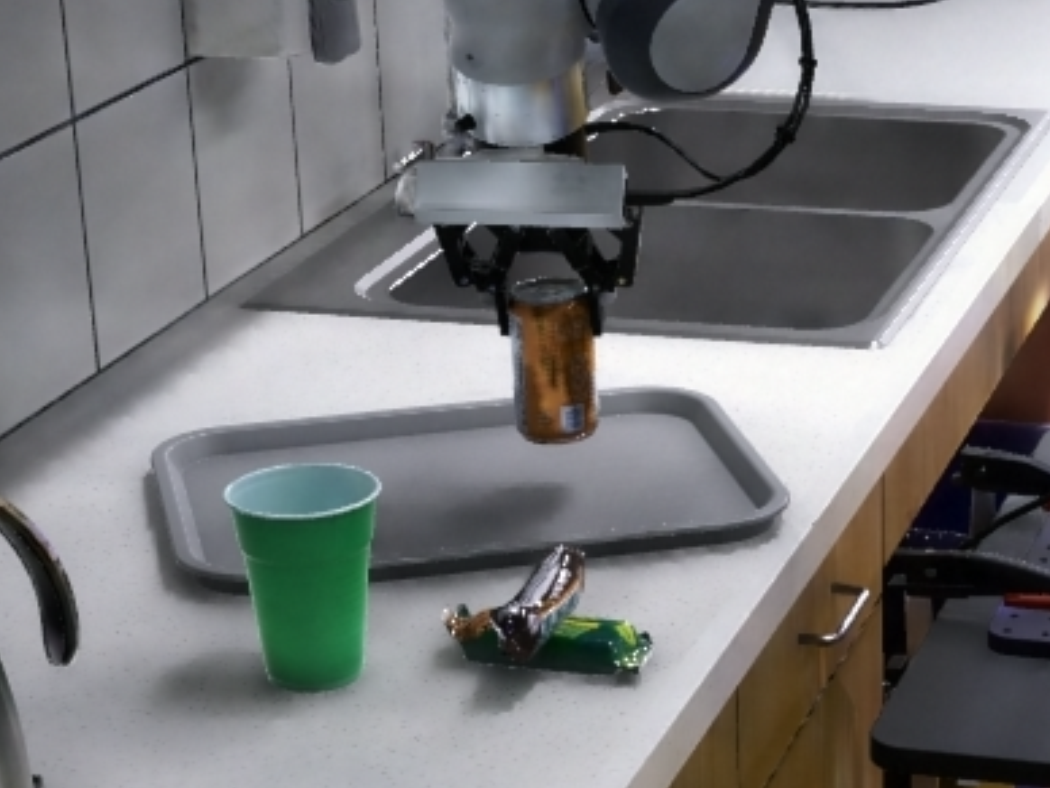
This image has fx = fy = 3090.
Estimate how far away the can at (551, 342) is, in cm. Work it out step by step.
Actual size ≈ 11.7 cm
Edge pixels: (548, 276), (558, 443)
Apparent size = √((558 - 548)² + (443 - 276)²) = 167 px
Depth = focal length · actual size / apparent size = 3090 · 11.7 / 167 = 216.5 cm
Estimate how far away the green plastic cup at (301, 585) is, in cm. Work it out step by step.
Actual size ≈ 14.1 cm
Edge pixels: (301, 463), (301, 693)
Apparent size = 693 - 463 = 230 px
Depth = focal length · actual size / apparent size = 3090 · 14.1 / 230 = 189.4 cm
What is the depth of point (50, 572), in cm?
166.2
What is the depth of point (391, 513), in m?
2.124
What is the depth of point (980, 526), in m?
2.231
